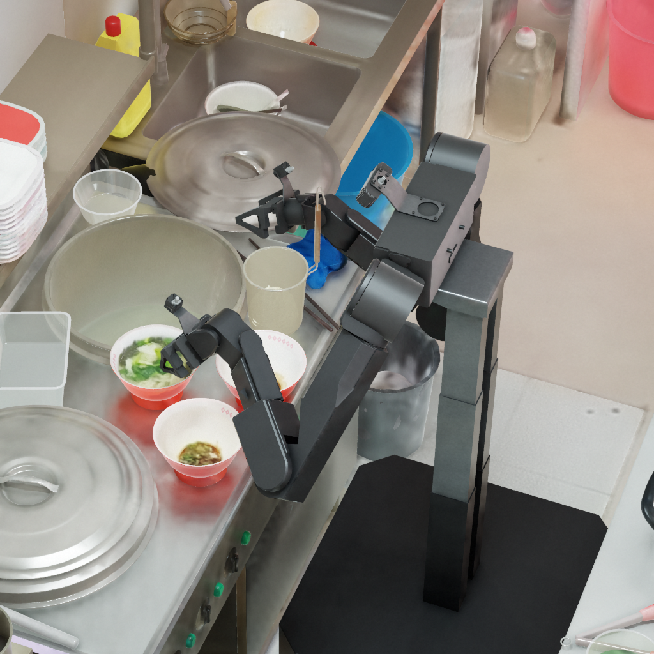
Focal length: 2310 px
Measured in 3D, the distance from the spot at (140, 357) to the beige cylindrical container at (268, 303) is 0.3 m.
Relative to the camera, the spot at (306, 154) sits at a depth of 5.1 m.
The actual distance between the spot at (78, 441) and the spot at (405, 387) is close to 1.3 m.
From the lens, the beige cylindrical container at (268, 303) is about 4.6 m away.
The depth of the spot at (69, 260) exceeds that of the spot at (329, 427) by 0.7 m.
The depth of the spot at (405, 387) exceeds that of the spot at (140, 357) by 0.9 m.
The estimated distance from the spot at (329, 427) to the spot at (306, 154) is 1.1 m.
